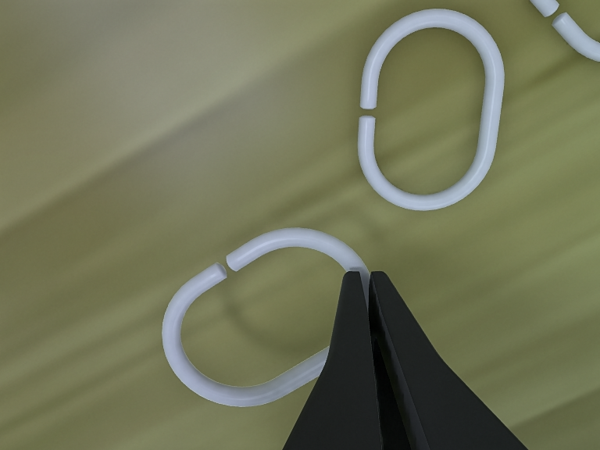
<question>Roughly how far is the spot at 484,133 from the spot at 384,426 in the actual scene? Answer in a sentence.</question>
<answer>In the real scene, the spot at 484,133 and the spot at 384,426 are separated by 85 millimetres, point to point.</answer>
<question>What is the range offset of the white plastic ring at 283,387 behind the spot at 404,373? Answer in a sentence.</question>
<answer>The depth of the white plastic ring at 283,387 minus the depth of the spot at 404,373 comes out to 46 millimetres.</answer>
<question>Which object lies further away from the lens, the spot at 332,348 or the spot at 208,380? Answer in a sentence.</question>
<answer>Measured from the camera, the farther of the spot at 332,348 and the spot at 208,380 is the spot at 208,380.</answer>
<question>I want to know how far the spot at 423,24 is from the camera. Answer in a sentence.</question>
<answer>The range from the camera to the spot at 423,24 is 147 millimetres.</answer>
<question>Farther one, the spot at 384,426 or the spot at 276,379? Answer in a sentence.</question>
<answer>Of the spot at 384,426 and the spot at 276,379, the one with the larger depth is the spot at 276,379.</answer>
